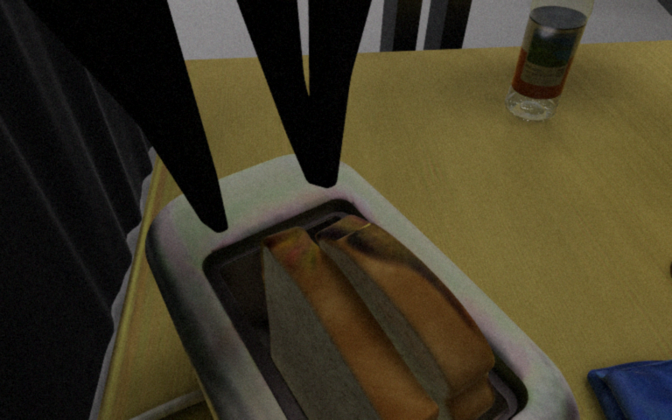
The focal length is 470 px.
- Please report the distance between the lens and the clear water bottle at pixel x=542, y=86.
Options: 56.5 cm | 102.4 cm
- 56.5 cm
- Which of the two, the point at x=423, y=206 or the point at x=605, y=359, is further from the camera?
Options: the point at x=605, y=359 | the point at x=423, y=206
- the point at x=423, y=206
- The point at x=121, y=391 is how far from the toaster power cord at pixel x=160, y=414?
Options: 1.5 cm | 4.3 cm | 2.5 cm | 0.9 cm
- 4.3 cm
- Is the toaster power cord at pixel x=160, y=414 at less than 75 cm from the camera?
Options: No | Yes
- Yes
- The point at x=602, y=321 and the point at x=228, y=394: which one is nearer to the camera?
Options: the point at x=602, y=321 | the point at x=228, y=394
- the point at x=228, y=394
